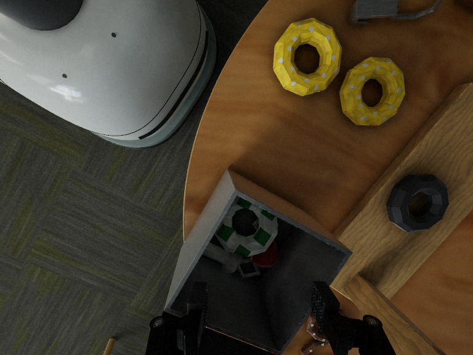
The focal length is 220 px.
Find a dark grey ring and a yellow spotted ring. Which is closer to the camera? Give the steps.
Dark grey ring: at (436, 193), depth ≈ 19.2 cm
Yellow spotted ring: at (313, 81), depth ≈ 17.1 cm
Comparison: 17.1 < 19.2
Closer to the camera: yellow spotted ring
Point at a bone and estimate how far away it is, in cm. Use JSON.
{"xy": [227, 260], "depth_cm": 19.4}
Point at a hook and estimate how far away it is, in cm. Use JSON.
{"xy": [358, 15], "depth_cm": 16.7}
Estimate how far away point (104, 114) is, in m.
0.519
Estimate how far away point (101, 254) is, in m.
0.994
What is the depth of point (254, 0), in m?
0.850
